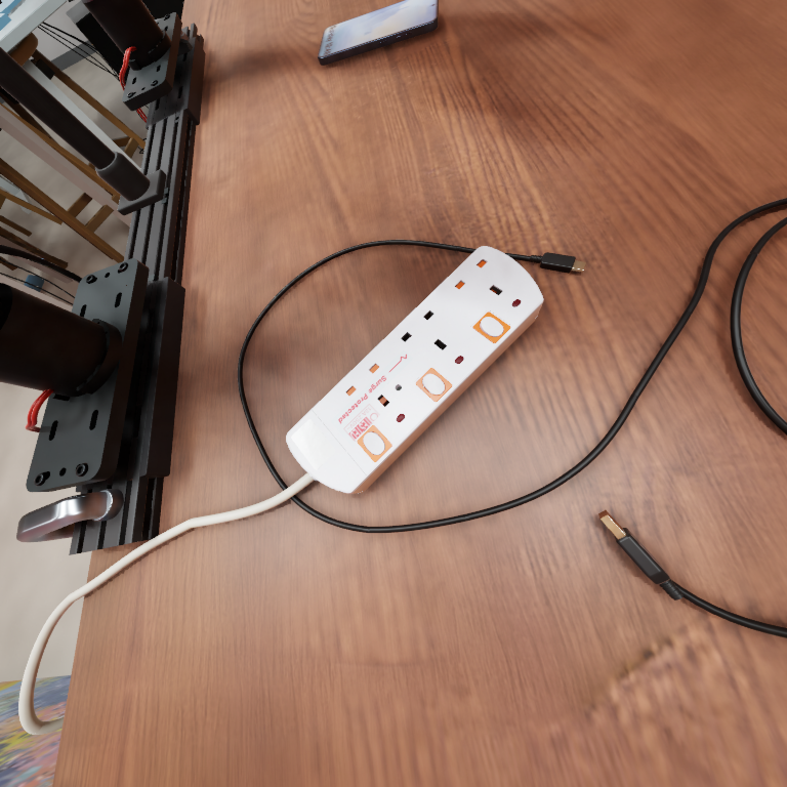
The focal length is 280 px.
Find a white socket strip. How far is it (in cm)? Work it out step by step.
Location: (426, 355)
Opposite edges: (311, 476), (521, 265)
Apparent span = √((521 − 311)² + (476 − 265)²) = 298 px
Real span ≈ 19.9 cm
Depth = focal length × real span ÷ apparent span = 280 × 19.9 ÷ 298 = 18.7 cm
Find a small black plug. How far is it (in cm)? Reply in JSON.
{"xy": [562, 261], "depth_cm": 20.5}
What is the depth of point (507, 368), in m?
0.198
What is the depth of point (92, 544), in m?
0.209
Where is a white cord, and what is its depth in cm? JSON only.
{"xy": [27, 687], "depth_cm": 21.3}
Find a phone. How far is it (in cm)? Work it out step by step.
Location: (398, 23)
Opposite edges: (319, 47), (438, 9)
Apparent span = √((438 − 319)² + (47 − 9)²) = 125 px
Real span ≈ 15.7 cm
Depth = focal length × real span ÷ apparent span = 280 × 15.7 ÷ 125 = 35.2 cm
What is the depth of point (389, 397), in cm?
18.3
